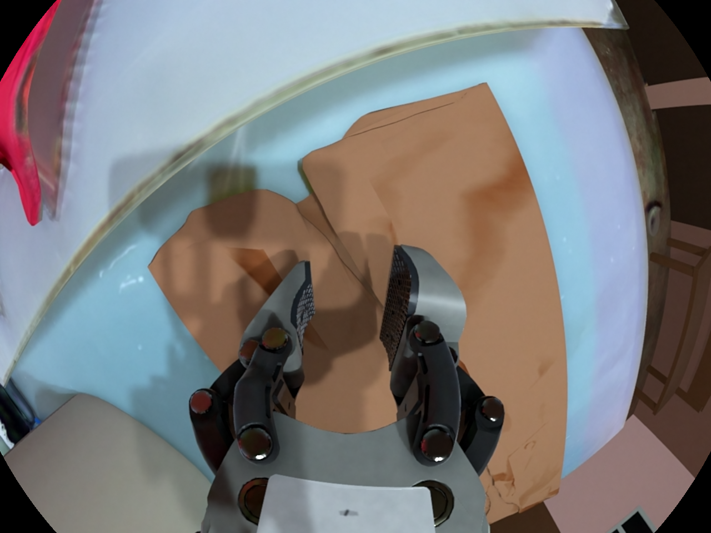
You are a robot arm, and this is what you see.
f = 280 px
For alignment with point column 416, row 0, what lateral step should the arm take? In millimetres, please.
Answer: 27 mm to the right
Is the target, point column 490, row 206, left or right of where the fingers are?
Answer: Right
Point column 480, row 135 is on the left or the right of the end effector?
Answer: Right
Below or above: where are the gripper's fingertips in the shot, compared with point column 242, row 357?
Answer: Above
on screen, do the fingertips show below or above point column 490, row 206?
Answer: Below
